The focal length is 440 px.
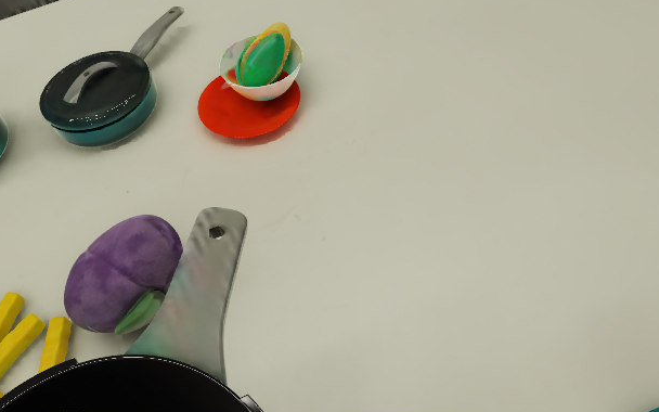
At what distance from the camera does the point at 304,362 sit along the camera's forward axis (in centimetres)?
28.7

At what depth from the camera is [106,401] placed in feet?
0.54

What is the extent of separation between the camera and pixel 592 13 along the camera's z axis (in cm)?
47.6

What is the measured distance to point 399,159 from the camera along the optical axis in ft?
1.24

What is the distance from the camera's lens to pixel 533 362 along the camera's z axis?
0.950 ft

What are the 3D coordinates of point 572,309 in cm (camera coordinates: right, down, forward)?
(14.2, 6.1, 30.8)

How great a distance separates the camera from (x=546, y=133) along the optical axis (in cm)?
38.9

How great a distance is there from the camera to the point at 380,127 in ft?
1.31

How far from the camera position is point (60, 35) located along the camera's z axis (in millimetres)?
510

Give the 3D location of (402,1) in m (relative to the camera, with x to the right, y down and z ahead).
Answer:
(0.074, -0.232, 0.508)

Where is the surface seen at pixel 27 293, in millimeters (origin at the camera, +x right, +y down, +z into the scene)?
(-237, 67, 312)

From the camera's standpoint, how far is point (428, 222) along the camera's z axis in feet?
1.13
